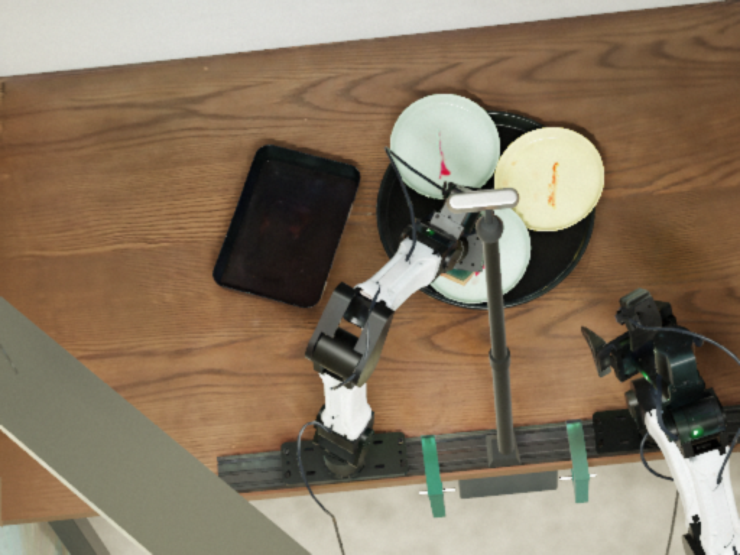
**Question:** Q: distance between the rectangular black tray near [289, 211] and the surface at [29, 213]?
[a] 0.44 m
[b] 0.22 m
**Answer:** a

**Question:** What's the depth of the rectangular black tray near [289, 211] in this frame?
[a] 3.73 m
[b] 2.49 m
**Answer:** a

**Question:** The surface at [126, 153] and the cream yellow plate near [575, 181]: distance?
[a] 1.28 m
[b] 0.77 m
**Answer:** b

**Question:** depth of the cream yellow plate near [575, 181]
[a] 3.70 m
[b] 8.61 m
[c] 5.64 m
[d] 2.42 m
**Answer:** a

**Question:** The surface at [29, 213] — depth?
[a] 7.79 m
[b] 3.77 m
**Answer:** b

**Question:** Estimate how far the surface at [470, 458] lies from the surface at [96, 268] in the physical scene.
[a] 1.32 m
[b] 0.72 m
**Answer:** b

